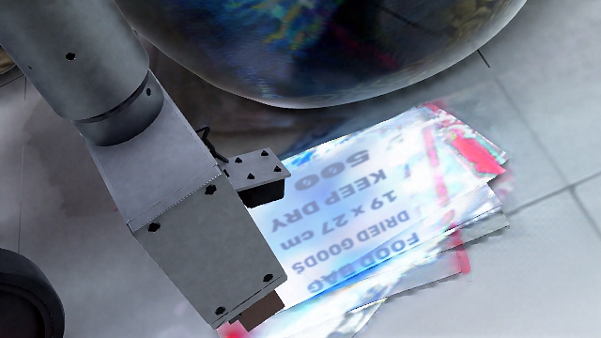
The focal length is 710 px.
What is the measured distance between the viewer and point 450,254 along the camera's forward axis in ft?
2.139

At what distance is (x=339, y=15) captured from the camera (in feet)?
2.065

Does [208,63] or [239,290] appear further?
[208,63]

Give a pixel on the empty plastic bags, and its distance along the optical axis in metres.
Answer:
(482, 176), 0.681 metres

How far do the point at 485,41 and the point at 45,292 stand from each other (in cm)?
50.8

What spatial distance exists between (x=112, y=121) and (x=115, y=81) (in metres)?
0.021

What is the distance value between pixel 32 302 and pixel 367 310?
1.030 ft

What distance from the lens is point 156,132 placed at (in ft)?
1.031

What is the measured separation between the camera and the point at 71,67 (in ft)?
0.923

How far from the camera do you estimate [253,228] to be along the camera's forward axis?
31.2cm

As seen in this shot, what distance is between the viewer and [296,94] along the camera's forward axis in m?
0.747

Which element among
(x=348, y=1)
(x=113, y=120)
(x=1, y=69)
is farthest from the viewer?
(x=1, y=69)

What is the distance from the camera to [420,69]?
73.5 cm

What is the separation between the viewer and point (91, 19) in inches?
10.89

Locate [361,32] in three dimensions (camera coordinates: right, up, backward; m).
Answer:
(0.055, 0.125, -0.652)

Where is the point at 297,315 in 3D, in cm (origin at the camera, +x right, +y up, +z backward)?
(-0.3, -13.8, -67.1)

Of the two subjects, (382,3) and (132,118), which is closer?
(132,118)

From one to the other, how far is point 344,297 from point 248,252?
0.362m
